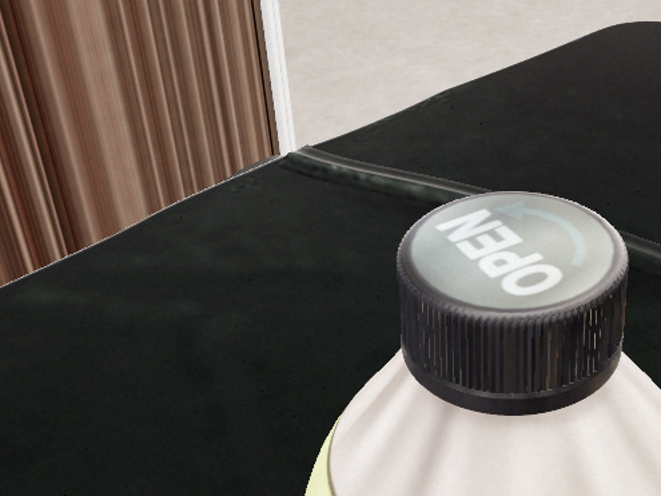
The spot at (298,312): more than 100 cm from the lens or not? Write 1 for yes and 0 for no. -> 0
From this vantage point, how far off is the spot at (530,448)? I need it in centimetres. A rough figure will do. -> about 15 cm
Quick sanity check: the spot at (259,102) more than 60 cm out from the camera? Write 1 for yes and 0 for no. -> 1
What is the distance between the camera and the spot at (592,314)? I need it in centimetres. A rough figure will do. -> about 14 cm
